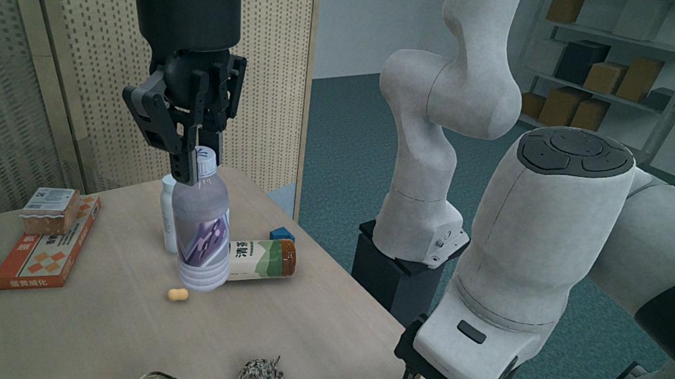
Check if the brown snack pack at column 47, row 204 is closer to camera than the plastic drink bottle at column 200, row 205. no
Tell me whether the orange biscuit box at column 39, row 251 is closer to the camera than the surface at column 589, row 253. no
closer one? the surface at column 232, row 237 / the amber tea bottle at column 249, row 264 the amber tea bottle at column 249, row 264
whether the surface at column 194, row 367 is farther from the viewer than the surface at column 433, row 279 no
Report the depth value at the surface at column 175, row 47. 287 mm
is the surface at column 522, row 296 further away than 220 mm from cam yes
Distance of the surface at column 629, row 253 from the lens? 284 mm
